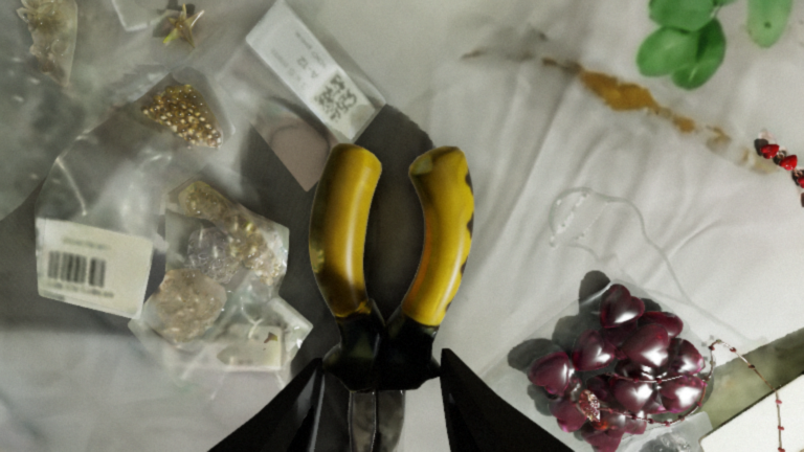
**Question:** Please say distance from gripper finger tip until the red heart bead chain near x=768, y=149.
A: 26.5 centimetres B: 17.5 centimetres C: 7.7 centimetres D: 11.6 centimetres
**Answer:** B

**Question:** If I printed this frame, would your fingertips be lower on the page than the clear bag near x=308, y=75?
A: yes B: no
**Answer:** A

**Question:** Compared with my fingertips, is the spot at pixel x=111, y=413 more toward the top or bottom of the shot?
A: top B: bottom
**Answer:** B

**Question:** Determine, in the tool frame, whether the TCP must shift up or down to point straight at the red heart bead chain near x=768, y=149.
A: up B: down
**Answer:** A

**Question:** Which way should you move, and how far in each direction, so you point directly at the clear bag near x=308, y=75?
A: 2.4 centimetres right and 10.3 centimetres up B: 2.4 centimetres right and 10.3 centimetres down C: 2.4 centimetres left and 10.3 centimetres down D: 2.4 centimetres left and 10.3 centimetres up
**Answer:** D

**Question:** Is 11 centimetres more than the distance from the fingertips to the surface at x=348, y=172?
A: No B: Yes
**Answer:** B

